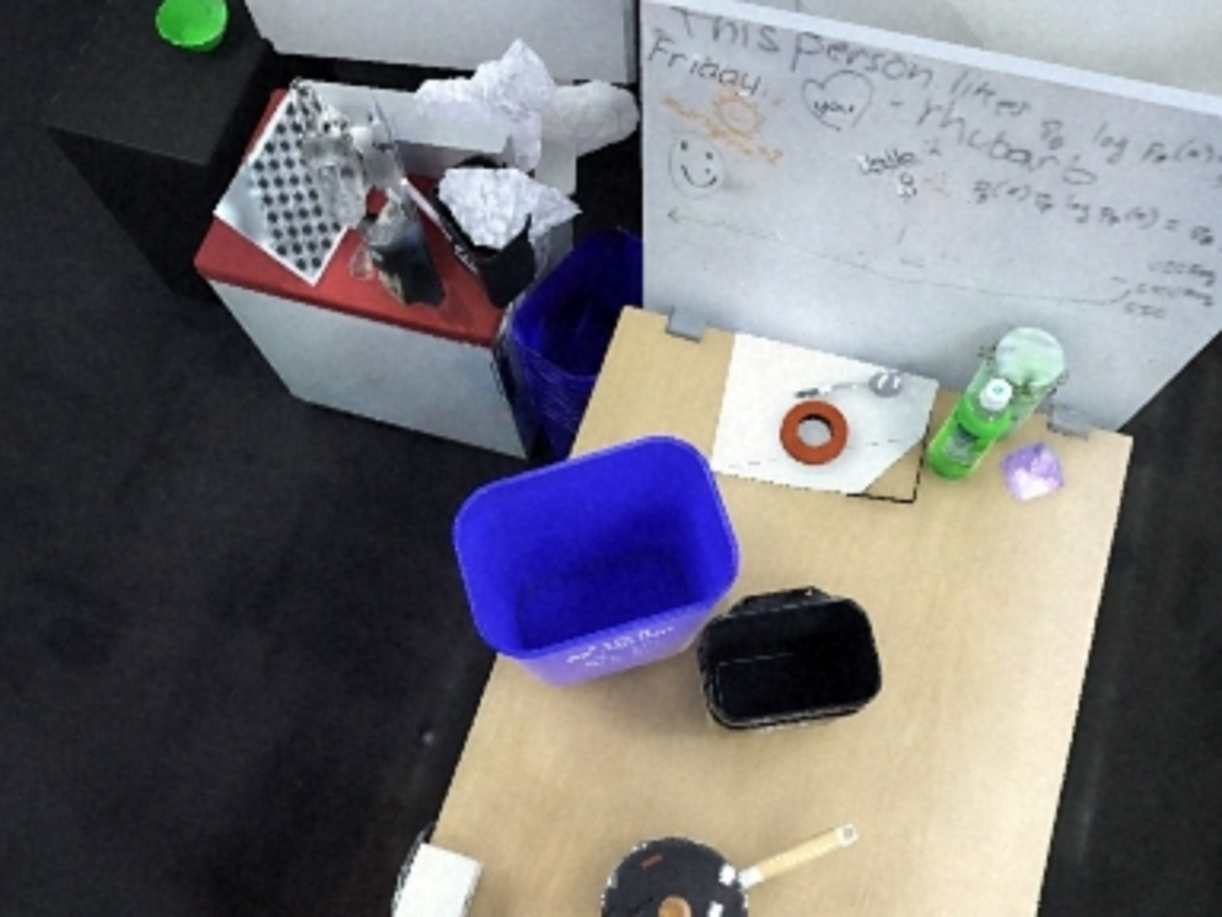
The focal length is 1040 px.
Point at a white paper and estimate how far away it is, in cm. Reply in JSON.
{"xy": [892, 421], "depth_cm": 144.9}
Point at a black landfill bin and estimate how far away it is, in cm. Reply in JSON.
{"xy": [813, 663], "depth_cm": 130.7}
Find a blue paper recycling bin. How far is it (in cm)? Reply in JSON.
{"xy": [583, 609], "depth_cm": 139.7}
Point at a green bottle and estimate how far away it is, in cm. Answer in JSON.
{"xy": [972, 428], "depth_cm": 127.7}
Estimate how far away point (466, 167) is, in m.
1.650
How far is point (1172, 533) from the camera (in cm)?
213.9
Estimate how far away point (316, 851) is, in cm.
206.2
